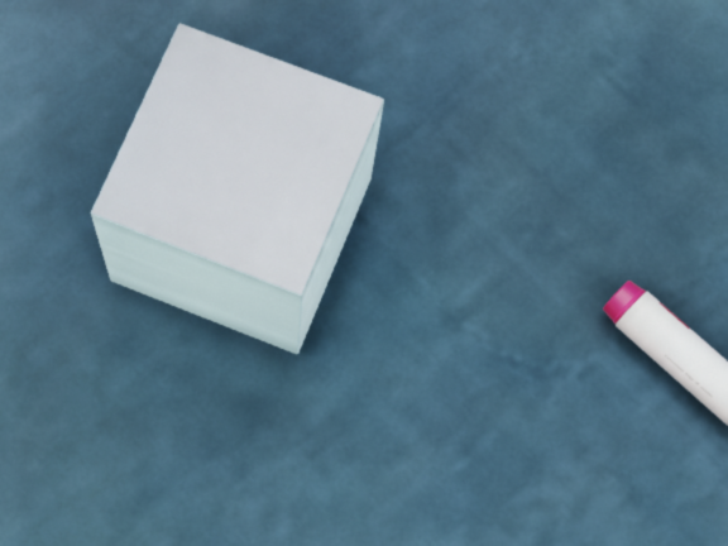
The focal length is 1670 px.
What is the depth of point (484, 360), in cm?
56.7
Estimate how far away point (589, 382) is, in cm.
56.5
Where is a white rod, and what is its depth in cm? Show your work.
Location: (651, 320)
Endpoints: (663, 368), (695, 332)
Size in the image = √((695 − 663)² + (368 − 332)²) = 48 px
Physical size ≈ 1.5 cm
Depth = focal length × physical size / size in the image = 1670 × 1.5 / 48 = 52.2 cm
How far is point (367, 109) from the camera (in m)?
0.520
